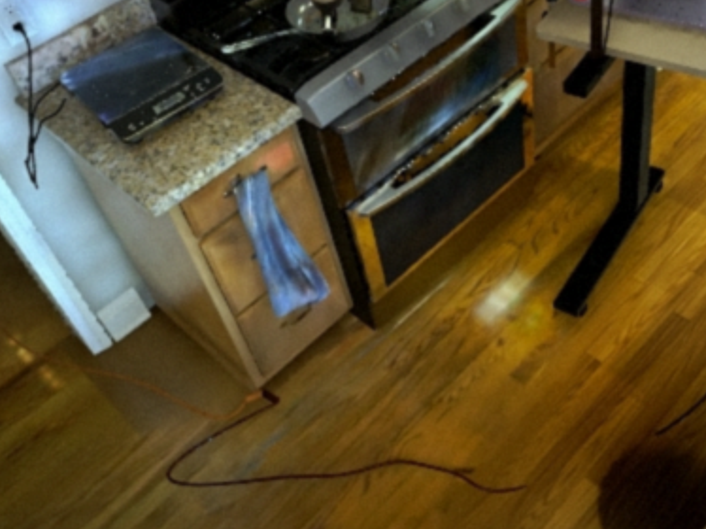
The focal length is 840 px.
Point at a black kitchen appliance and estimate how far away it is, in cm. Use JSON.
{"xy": [146, 101], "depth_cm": 195.2}
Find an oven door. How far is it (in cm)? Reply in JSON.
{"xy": [486, 63], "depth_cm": 234.6}
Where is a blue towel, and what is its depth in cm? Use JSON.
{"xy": [280, 250], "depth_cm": 208.6}
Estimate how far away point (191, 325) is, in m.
2.558
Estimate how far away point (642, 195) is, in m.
2.705
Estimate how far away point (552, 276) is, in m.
2.658
